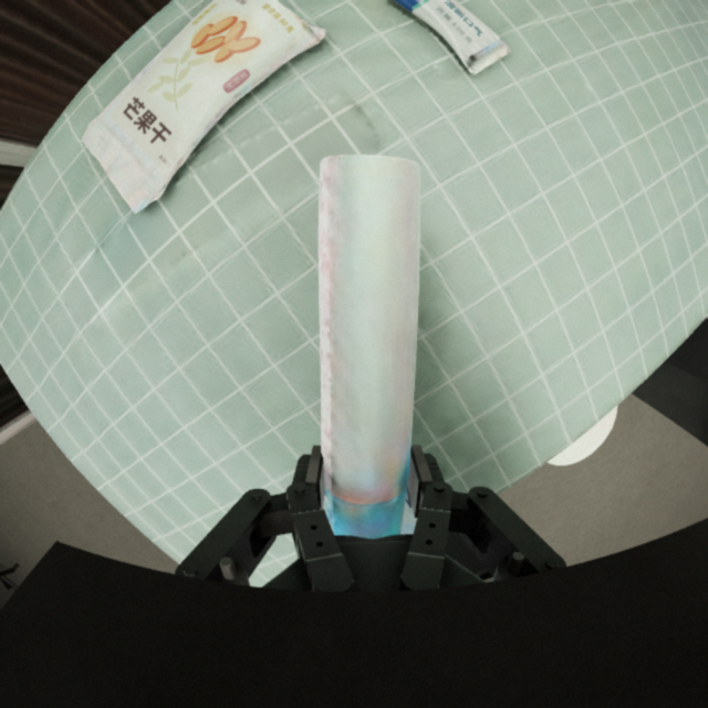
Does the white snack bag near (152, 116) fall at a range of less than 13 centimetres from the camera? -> Nope.
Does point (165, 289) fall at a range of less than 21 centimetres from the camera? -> Nope.
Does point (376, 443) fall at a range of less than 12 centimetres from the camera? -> Nope.
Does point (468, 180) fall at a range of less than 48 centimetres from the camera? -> Yep.
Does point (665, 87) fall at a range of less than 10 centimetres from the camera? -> Nope.
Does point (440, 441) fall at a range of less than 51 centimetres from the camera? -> Yep.
